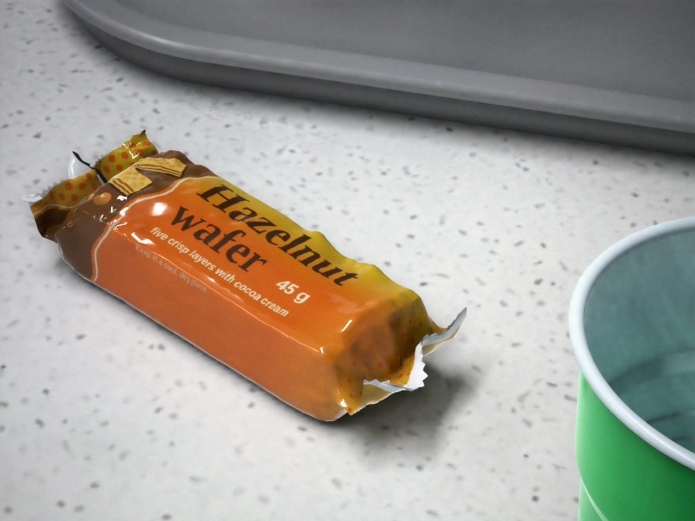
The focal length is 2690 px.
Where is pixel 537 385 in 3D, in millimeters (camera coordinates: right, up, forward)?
(49, -32, 698)

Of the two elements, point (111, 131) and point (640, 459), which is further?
point (111, 131)

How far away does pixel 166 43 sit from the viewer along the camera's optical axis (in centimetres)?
78.0

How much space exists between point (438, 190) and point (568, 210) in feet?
0.122

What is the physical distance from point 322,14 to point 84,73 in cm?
8.3

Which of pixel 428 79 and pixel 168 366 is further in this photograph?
pixel 428 79

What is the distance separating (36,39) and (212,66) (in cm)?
5.7

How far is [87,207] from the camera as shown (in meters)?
0.701

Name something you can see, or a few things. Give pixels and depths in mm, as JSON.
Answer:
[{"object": "orange yellow packet", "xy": [187, 228], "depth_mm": 693}]

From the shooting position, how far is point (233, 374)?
0.687 meters

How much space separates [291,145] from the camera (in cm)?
77.7

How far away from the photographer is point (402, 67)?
783 millimetres

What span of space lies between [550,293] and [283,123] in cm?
10.4

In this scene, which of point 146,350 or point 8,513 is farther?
point 146,350

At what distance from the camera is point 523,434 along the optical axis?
26.79 inches

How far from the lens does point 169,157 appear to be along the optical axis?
717mm

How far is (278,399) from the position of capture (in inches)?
26.79

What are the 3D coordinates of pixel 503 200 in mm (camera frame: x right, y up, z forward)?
(45, 17, 767)
